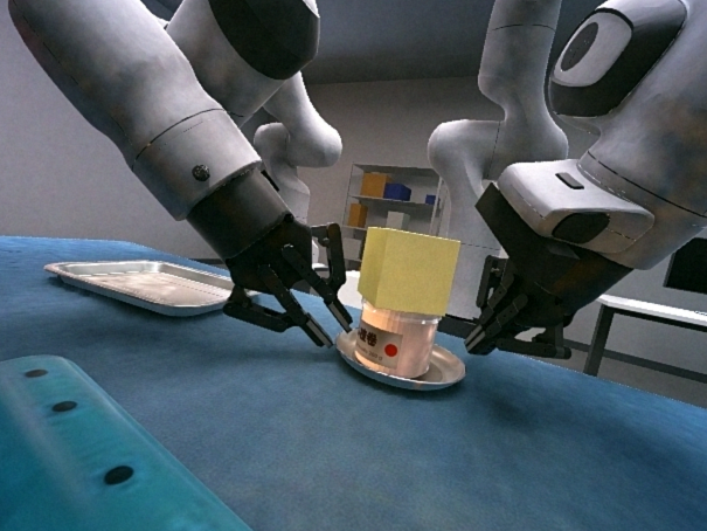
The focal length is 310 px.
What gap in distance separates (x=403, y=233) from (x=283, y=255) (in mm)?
106

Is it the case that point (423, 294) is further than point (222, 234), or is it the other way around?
point (423, 294)

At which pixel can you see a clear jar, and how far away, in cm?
[401, 358], 29.1 cm

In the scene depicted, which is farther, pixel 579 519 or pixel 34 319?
pixel 34 319

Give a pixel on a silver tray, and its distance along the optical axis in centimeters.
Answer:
[187, 300], 42.6 centimeters

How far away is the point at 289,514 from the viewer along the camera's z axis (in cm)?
14.2

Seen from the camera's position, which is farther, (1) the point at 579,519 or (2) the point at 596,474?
(2) the point at 596,474

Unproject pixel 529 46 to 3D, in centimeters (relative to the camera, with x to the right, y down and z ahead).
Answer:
(29.1, -36.2, 52.6)

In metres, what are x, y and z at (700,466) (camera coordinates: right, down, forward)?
(0.267, 0.155, 0.245)

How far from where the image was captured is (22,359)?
0.152 metres

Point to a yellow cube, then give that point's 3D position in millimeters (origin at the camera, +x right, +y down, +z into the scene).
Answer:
(407,259), at (47, -5, 274)

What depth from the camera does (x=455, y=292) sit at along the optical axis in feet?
2.025

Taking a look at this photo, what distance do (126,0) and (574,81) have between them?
1.054 ft

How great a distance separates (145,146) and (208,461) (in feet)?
0.668

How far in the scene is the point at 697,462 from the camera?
0.816 feet

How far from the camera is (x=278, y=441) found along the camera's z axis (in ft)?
0.614

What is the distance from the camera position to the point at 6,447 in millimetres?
107

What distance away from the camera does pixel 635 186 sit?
0.197m

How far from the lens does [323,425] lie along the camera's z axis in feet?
0.691

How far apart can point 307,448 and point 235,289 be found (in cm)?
15.1
